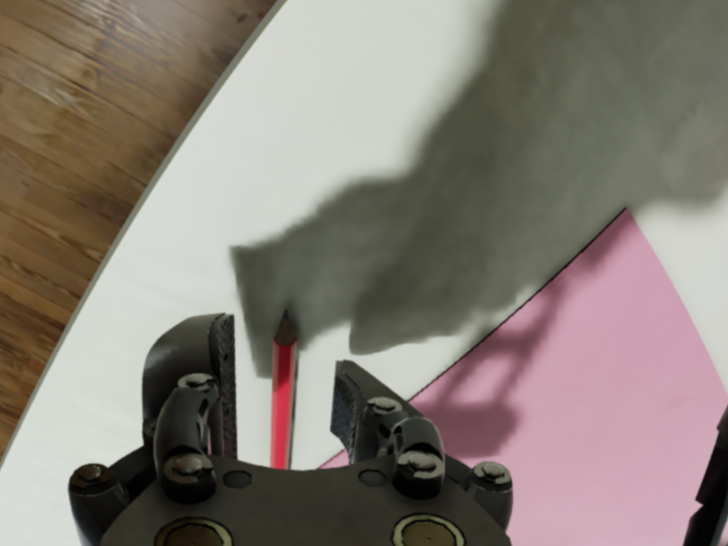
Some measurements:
(1) For this image, determine the depth of pixel (x=447, y=480). Answer in cm. Number only.
Solution: 9.2
(2) From the camera, how far is the red pencil seen at (x=283, y=425)? Answer in cm. Number only.
Solution: 19.6
(3) What is the true 3D distance from pixel (x=520, y=279) to the red pencil seen at (x=283, y=425)? Answer in cm. Number only.
Solution: 11.1
(4) I'd like the distance from the camera to pixel (x=132, y=311). Answer in cm. Number only.
Solution: 16.3
